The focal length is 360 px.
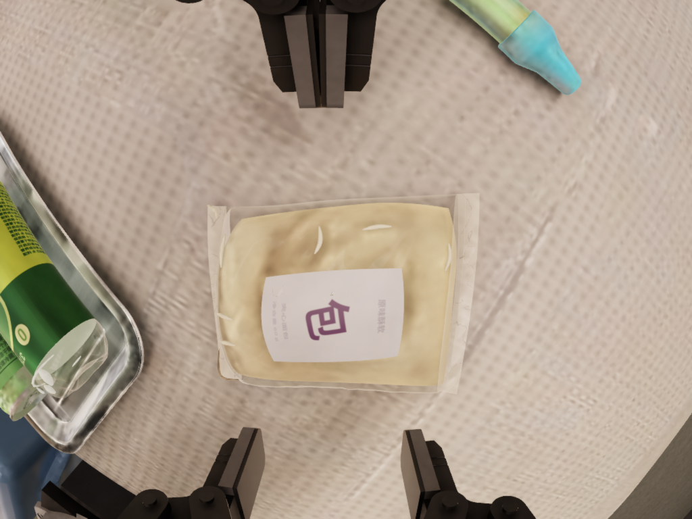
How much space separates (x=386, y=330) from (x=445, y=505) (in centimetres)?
8.0

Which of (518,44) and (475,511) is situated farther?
(518,44)

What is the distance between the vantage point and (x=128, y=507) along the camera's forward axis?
0.078 m

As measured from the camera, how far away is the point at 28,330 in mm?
142

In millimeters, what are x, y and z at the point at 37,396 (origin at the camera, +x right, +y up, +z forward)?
(-247, -109, 197)

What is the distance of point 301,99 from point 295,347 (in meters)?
0.105

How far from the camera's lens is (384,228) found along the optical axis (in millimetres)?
157

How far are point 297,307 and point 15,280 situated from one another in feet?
0.554

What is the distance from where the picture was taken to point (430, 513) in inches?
3.36

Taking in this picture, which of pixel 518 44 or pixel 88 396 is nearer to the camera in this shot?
pixel 518 44

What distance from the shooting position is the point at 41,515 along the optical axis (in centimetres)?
23.6

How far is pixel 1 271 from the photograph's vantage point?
14.0 centimetres

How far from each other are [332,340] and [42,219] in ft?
0.641

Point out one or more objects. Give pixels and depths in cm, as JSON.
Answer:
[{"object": "plastic food bag", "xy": [319, 301], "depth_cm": 15.2}]

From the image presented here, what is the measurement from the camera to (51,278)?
6.53 inches

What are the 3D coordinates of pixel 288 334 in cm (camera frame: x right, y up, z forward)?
(-2.5, -3.3, 15.5)

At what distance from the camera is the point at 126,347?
0.199 meters

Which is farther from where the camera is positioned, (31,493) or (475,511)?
(31,493)
